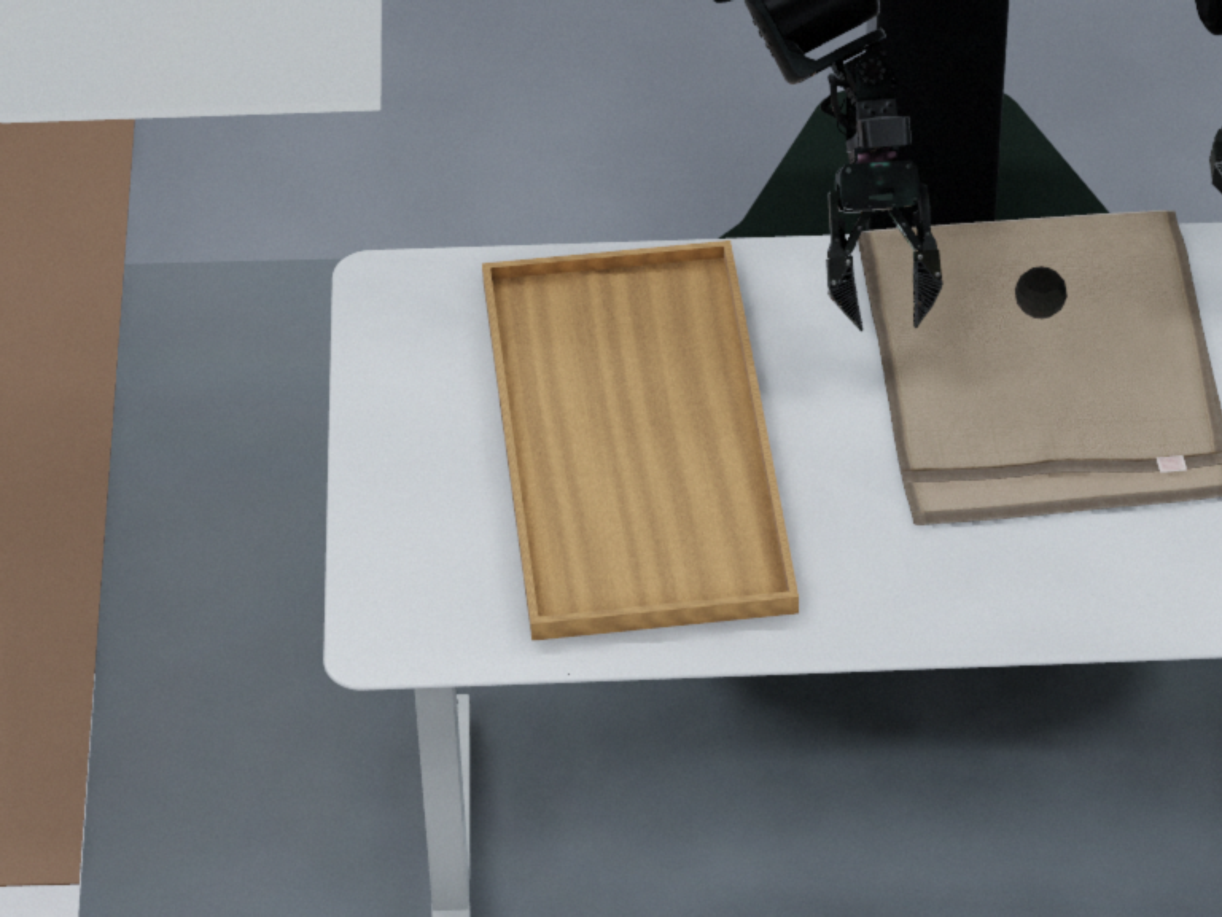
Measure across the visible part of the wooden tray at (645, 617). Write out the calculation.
True size ~ 25.2 cm
Endpoints: (531, 629), (790, 602)
Size in pixels = sqrt((790 - 531)**2 + (629 - 602)**2) = 260 px
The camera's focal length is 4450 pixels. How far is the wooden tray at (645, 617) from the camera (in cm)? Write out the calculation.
Depth = focal length * true size / size in pixels = 4450 * 25.2 / 260 = 431.3 cm
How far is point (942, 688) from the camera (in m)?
5.296
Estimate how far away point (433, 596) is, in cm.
433.3
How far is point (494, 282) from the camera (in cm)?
462.0
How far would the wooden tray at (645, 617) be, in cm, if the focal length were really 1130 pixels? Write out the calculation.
Depth = focal length * true size / size in pixels = 1130 * 25.2 / 260 = 109.5 cm
